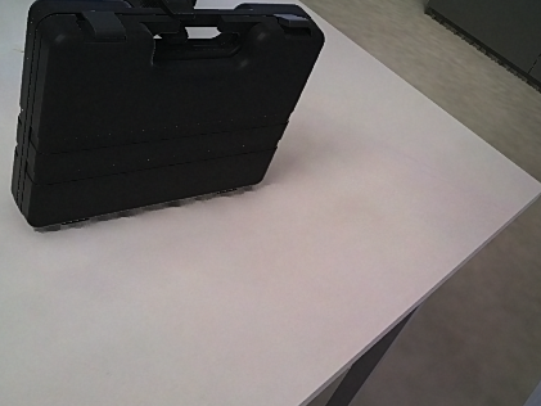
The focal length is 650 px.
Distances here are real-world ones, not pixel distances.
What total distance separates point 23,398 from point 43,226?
0.567 feet

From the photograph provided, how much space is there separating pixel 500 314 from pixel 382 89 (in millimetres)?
1114

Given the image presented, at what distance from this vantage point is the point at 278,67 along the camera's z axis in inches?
24.78

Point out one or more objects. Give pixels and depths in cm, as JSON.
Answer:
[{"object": "black carrying case", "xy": [235, 95], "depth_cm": 62.7}]

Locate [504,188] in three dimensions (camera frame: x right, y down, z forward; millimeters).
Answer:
(357, -23, 962)

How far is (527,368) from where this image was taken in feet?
5.81

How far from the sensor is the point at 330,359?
24.35 inches

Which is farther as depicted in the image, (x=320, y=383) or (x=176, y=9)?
(x=320, y=383)

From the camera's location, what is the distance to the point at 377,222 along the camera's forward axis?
80.0 cm

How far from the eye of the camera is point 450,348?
1.74 metres

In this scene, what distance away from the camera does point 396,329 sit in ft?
3.79

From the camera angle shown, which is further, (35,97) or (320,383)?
(320,383)

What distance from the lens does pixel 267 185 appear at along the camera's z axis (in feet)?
2.58

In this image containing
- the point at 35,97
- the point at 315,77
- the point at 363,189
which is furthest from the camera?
the point at 315,77

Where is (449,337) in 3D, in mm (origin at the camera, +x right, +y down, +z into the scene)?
(501, 377, 1769)

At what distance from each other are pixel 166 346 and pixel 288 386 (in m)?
0.12

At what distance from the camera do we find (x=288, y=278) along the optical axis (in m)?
0.68

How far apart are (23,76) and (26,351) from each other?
0.22 meters
